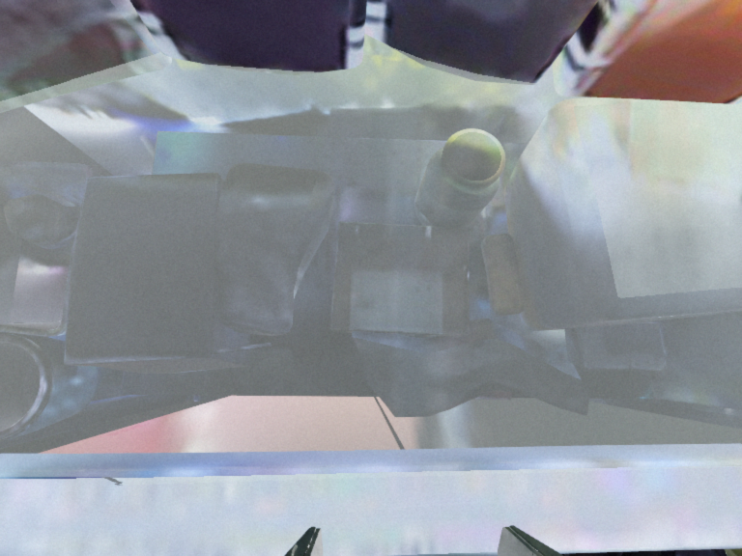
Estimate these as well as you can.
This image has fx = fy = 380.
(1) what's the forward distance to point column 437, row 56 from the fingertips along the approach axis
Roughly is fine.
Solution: 0.22 meters
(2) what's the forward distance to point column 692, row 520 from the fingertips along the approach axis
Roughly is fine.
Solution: 0.07 meters
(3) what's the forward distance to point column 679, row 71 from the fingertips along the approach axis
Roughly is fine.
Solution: 0.18 meters
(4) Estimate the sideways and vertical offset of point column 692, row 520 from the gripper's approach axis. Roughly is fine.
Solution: right: 0.16 meters, down: 0.10 meters
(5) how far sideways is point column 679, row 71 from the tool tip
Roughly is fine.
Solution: right: 0.17 meters
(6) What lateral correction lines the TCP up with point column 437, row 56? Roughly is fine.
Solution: right: 0.03 meters
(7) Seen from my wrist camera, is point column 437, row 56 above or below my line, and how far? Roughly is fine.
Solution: up: 0.13 meters
